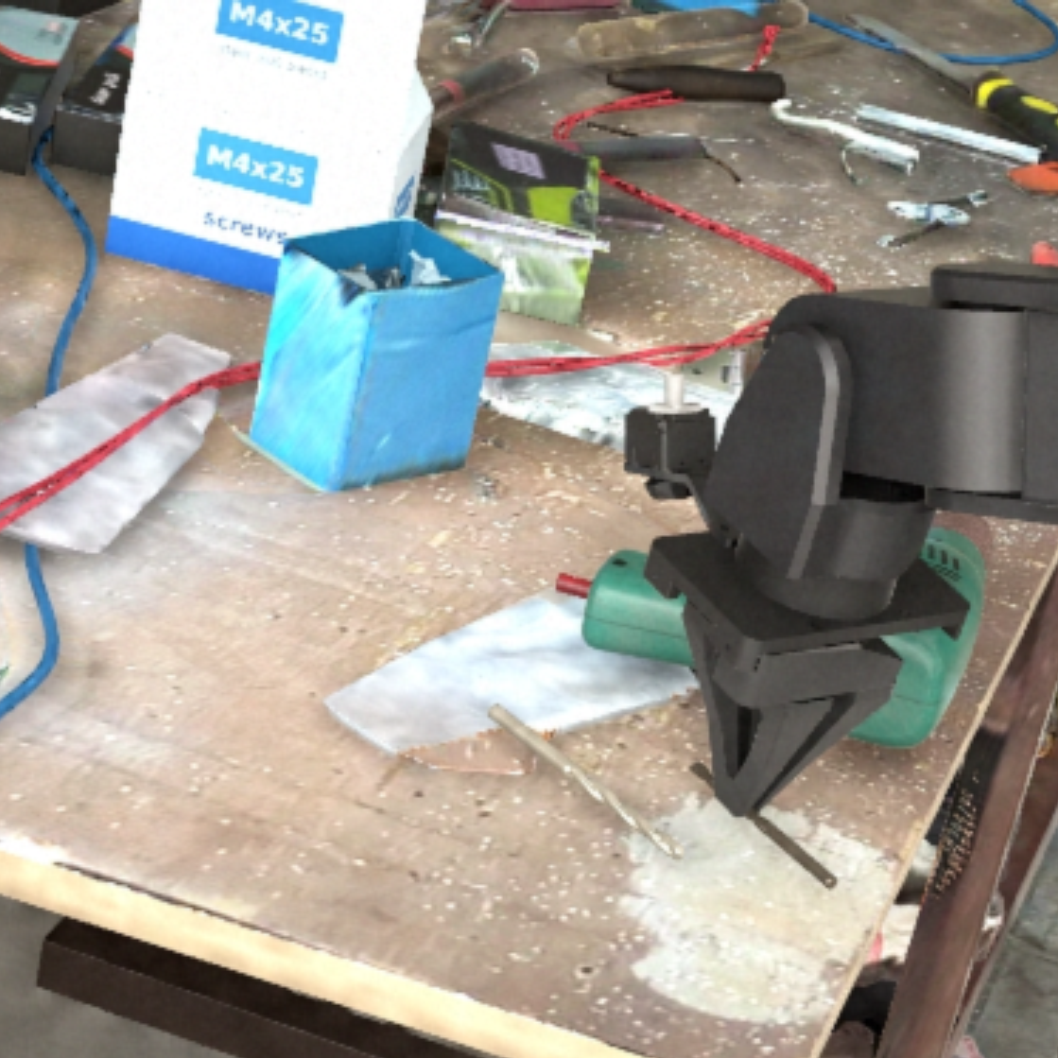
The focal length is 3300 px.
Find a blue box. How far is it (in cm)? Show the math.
Location: (372, 344)
Edge pixels: (353, 487), (401, 219)
Apparent span = √((401 − 353)² + (487 − 219)²) = 272 px
Physical span ≈ 12.2 cm
Depth = focal length × physical span / apparent span = 3300 × 12.2 / 272 = 148.0 cm
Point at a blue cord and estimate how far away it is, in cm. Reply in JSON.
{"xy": [43, 670], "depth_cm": 119.0}
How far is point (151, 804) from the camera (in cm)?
113.9
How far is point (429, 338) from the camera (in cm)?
137.5
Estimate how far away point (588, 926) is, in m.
1.134
